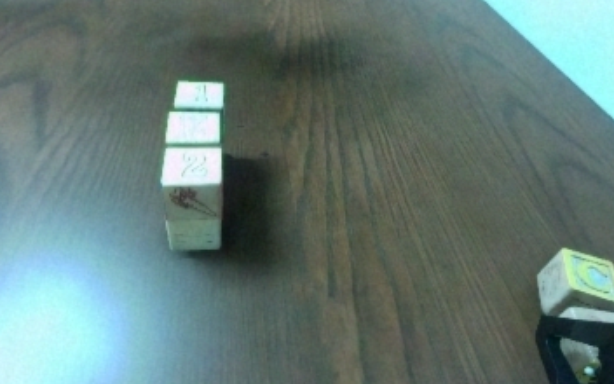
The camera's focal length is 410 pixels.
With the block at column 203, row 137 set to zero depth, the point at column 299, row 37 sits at twenty-three centimetres.
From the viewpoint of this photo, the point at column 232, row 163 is thirty-one centimetres away.
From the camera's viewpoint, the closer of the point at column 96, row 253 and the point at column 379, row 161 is the point at column 96, row 253.
